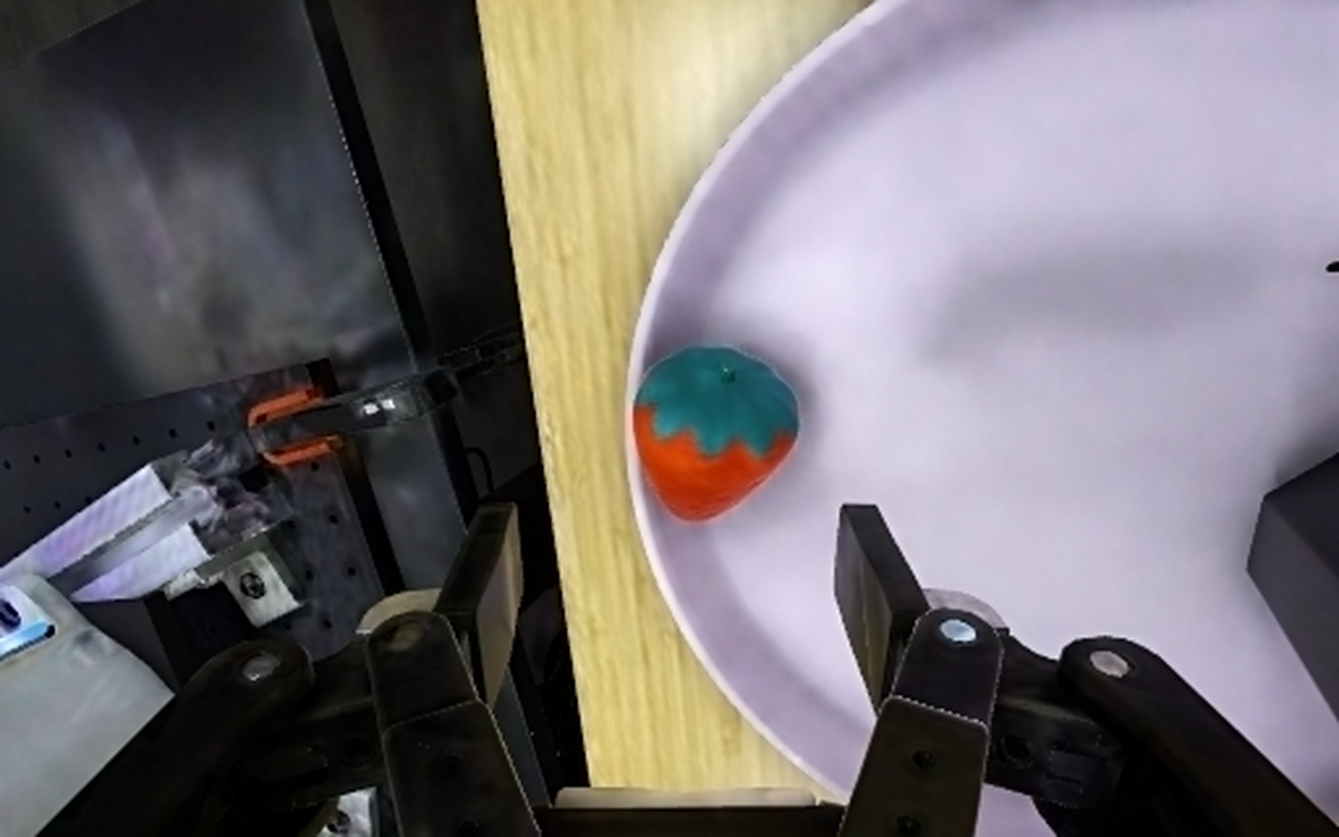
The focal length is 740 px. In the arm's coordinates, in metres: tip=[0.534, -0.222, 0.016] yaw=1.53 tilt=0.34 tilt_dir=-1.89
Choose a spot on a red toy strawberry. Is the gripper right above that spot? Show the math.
Red toy strawberry: at (691, 427)
Where the gripper would land: (720, 469)
Gap right in the picture ≈ -0.006 m
Gap up in the picture ≈ 0.012 m
Picture right, in the arm's axes = (cos(yaw), sin(yaw)) = (cos(1.53), sin(1.53)) = (0.041, 0.999)
Picture up, in the arm's axes = (-sin(yaw), cos(yaw)) = (-0.999, 0.041)
Move = gap right * picture right + gap up * picture up = -0.006 * (0.041, 0.999) + 0.012 * (-0.999, 0.041) = (-0.012, -0.006) m
Target = tip + move = (0.534, -0.222) + (-0.012, -0.006) = (0.522, -0.228) m
Distance to move = sqrt((-0.012)^2 + (-0.006)^2) = 0.013 m
Lined up (within 0.02 m)? 0.013 < 0.02, so yes
